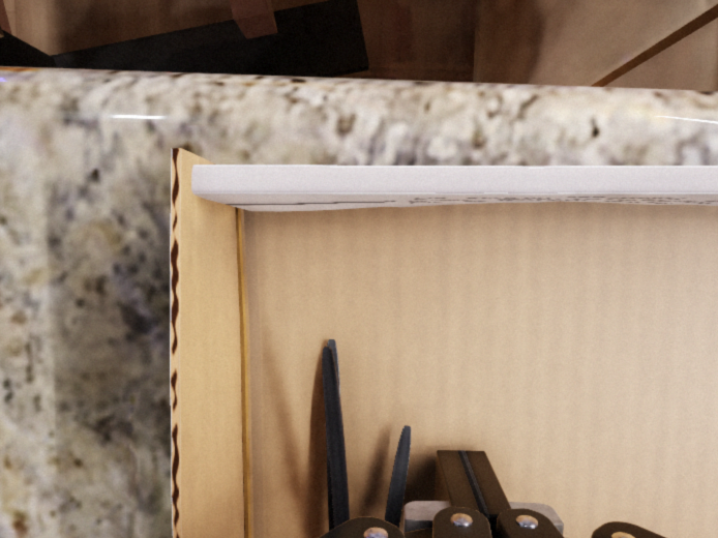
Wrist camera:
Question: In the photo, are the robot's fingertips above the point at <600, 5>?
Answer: No.

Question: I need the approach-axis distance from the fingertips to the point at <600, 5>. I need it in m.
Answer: About 0.242 meters, forward only.

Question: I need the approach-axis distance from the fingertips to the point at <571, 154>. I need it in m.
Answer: About 0.006 meters, forward only.

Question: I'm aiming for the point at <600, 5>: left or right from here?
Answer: Right, no doubt.

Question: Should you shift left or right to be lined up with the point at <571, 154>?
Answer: The point at <571, 154>? right.

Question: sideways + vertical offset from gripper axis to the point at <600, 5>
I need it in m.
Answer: Move 0.124 meters right and 0.216 meters up.

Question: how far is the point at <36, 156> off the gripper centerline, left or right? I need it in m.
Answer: About 0.117 meters left.

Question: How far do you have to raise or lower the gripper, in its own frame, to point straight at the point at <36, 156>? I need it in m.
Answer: The gripper should go 0.093 meters up.

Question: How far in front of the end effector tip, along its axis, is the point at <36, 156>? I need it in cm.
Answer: Close to 0.5 centimeters.

